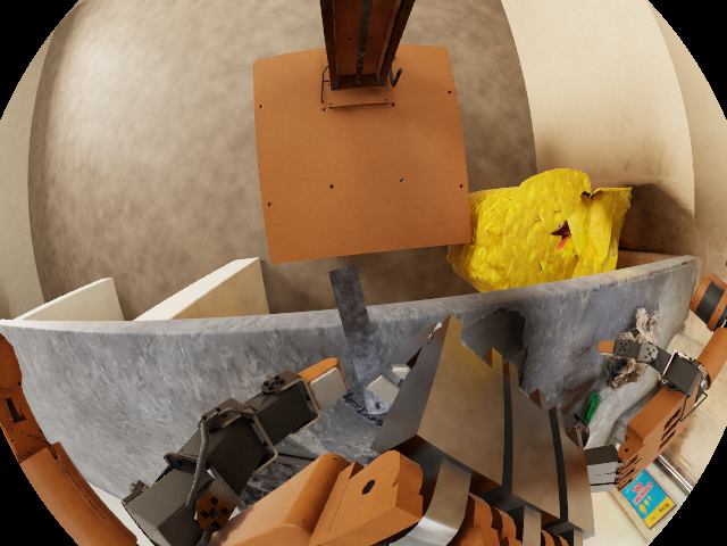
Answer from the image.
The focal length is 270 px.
Question: Depth reading at the flat metal strip at [348, 308]?
Answer: Around 10.3 in.

Question: Depth reading at the spot at pixel [232, 67]?
Answer: Around 32.5 in.

Question: Depth reading at the spot at pixel [474, 232]?
Answer: Around 30.2 in.

Question: Depth reading at the spot at pixel [536, 179]?
Answer: Around 22.0 in.

Question: Depth reading at the spot at pixel [205, 245]?
Answer: Around 39.8 in.

Question: Depth reading at the spot at pixel [224, 239]?
Answer: Around 39.8 in.

Question: The spot at pixel [227, 440] is less than 9.9 in from camera, true? Write 1 for yes and 0 for no.
Answer: 1

Question: So how far away from us is the spot at pixel [168, 40] in this picture?
Answer: Around 28.8 in.

